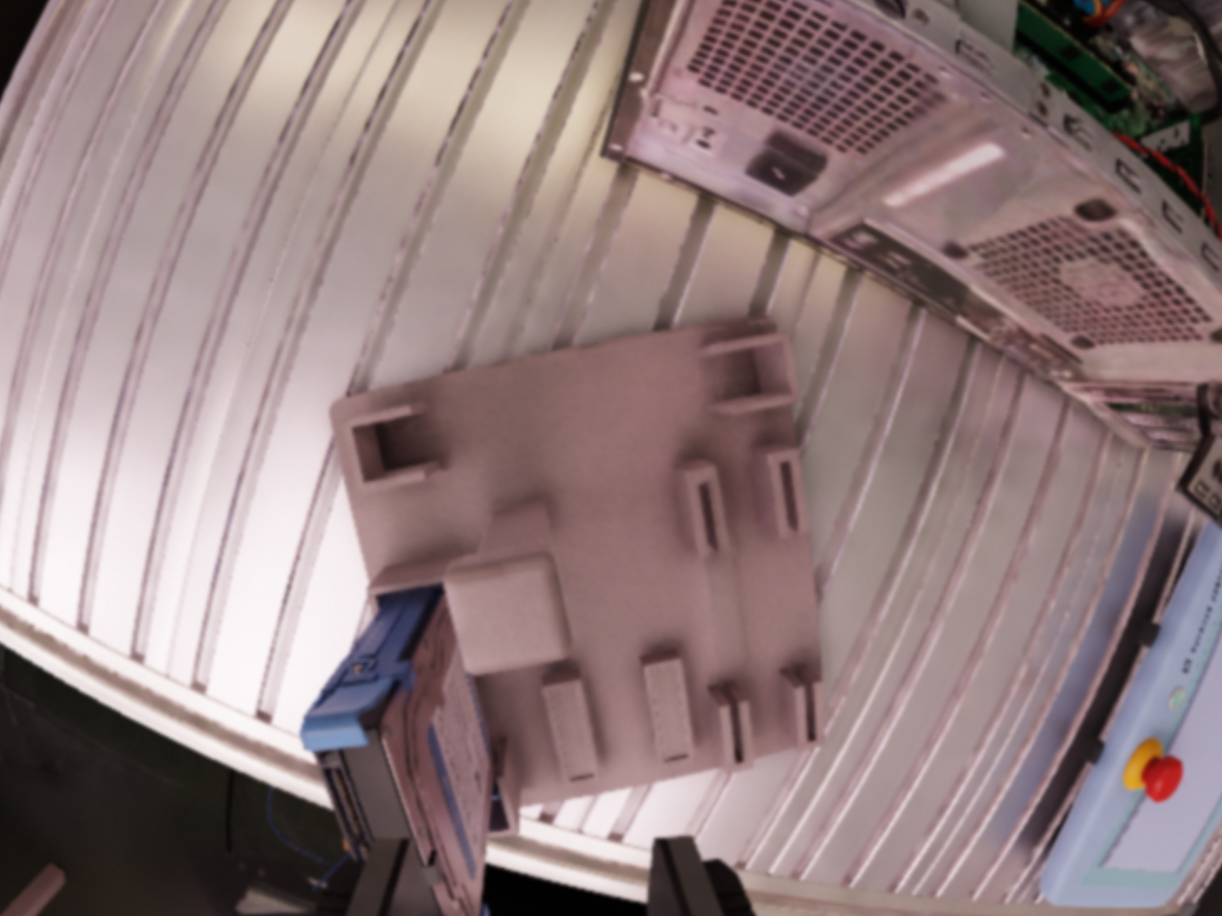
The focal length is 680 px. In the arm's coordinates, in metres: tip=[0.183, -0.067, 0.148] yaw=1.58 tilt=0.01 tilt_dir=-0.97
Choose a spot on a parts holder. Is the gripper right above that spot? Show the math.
Parts holder: at (575, 486)
Going straight down, the gripper lands at: (535, 592)
Gap right in the picture ≈ 0.018 m
Gap up in the picture ≈ 0.050 m
Picture right, in the arm's axes = (cos(yaw), sin(yaw)) = (cos(1.58), sin(1.58)) = (-0.009, 1.000)
Picture up, in the arm's axes = (-sin(yaw), cos(yaw)) = (-1.000, -0.009)
Move = gap right × picture right + gap up × picture up = 0.018 × (-0.009, 1.000) + 0.050 × (-1.000, -0.009) = (-0.050, 0.018) m
Goal = tip + move = (0.183, -0.067) + (-0.050, 0.018) = (0.133, -0.049) m
Distance to move = √((-0.050)² + 0.018²) = 0.053 m
Lined up (within 0.02 m)? 0.053 ≥ 0.02, so no
